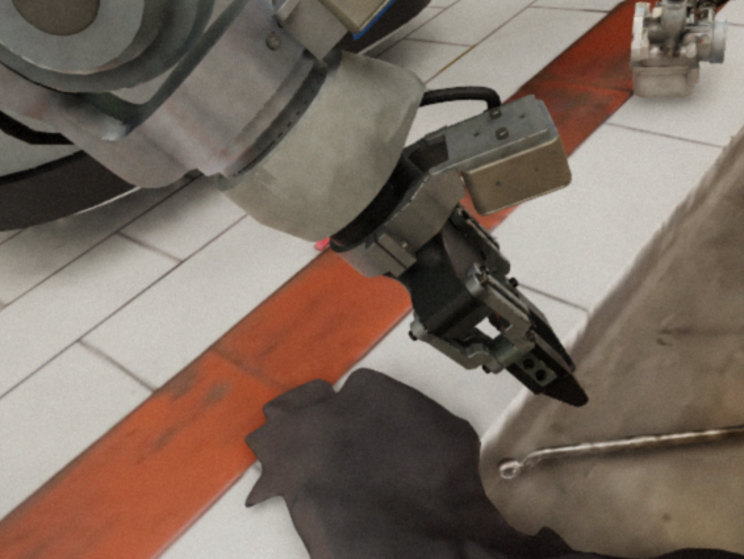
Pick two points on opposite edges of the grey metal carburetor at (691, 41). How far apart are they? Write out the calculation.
Actual size ≈ 7.4 cm
Edge pixels: (632, 27), (725, 49)
Size in the image = √((725 - 632)² + (49 - 27)²) = 96 px
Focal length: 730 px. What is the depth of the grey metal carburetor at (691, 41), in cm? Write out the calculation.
Depth = focal length · actual size / size in the image = 730 · 7.4 / 96 = 56.3 cm
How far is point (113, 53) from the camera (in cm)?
23.8
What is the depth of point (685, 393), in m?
0.447
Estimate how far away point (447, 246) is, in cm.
32.3
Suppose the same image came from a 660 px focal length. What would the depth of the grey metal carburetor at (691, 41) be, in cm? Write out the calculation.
Depth = focal length · actual size / size in the image = 660 · 7.4 / 96 = 50.9 cm
